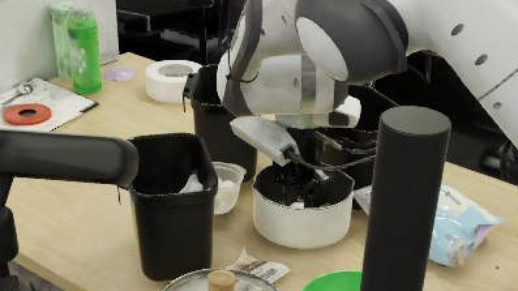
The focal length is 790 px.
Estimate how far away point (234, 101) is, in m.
1.061
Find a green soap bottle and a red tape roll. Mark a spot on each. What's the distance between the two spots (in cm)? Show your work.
Green soap bottle: at (78, 35), depth ≈ 167.8 cm
Red tape roll: at (42, 116), depth ≈ 162.0 cm
Gap in the image plane ≈ 19.2 cm
Depth gap = 167.8 − 162.0 = 5.8 cm
Straight-line distance = √(gap in the image plane² + depth gap²) = √(19.2² + 5.8²) = 20.1 cm
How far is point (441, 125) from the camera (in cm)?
31.8
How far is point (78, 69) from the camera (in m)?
1.724
